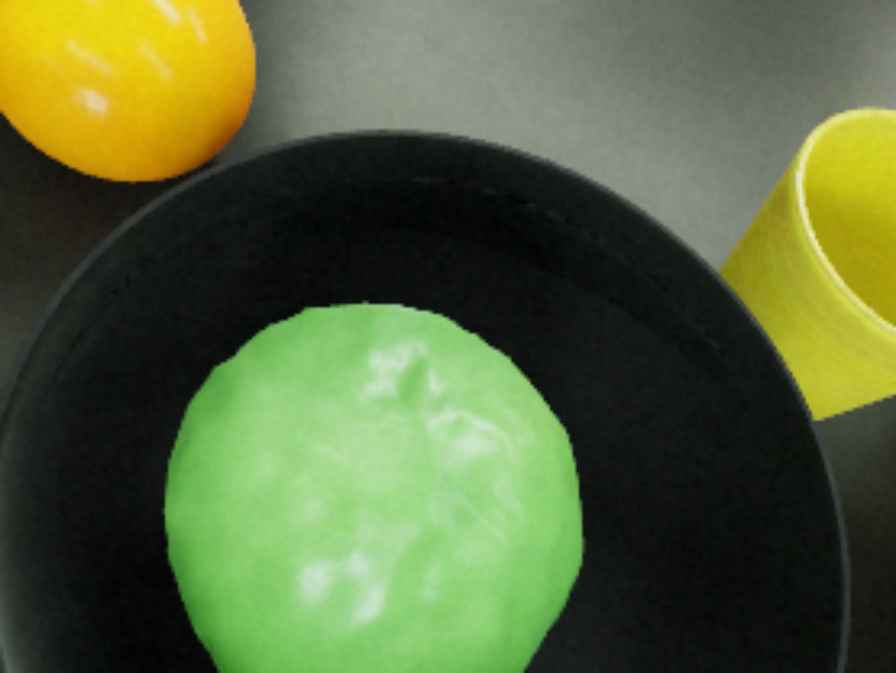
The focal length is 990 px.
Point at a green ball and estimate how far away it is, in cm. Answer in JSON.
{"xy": [367, 603], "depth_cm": 15.5}
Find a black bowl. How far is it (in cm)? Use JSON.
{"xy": [283, 215], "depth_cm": 22.7}
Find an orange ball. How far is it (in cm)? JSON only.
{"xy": [88, 43], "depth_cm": 25.4}
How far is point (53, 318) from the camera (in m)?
0.18
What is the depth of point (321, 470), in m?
0.16
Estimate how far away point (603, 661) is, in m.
0.23
